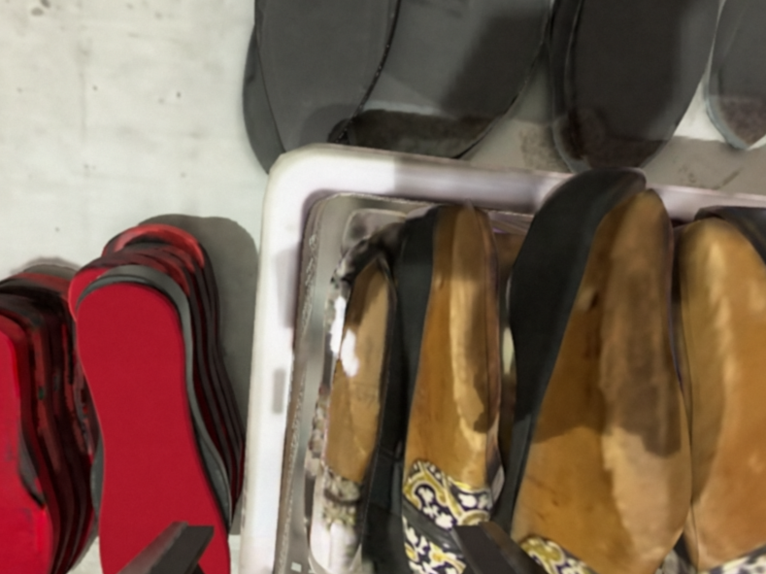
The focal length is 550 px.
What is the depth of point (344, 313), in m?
0.329
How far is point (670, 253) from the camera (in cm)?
17.4
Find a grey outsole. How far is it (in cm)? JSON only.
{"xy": [619, 26], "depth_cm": 32.9}
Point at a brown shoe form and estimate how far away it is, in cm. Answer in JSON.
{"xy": [594, 470], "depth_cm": 17.6}
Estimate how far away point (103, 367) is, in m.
0.279
